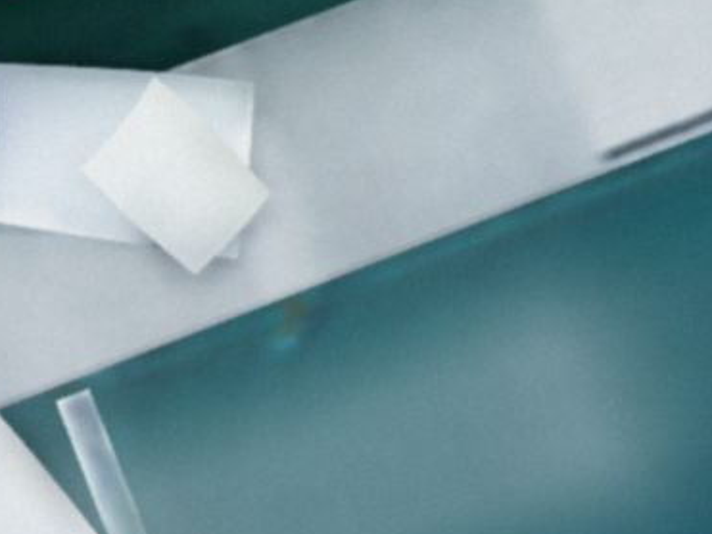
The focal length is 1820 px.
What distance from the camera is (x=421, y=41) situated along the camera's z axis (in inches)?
12.35

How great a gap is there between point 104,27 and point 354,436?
3.25 inches

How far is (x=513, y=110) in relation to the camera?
0.315m

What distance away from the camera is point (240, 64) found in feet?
1.014

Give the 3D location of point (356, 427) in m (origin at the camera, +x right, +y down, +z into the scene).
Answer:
(0.000, 0.026, 0.307)

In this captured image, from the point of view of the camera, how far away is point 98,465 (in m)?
0.300

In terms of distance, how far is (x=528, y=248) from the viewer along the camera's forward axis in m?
0.314

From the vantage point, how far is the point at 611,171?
0.317 meters

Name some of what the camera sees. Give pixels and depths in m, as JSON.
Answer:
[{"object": "white paper scrap", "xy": [47, 177], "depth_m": 0.302}]

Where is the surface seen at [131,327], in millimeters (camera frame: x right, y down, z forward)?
(-37, 10, 303)

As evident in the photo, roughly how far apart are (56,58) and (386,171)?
0.199 ft

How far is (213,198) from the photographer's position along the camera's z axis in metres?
0.303

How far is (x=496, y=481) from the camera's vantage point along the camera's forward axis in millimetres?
309

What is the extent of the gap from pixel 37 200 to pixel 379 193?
0.058 meters
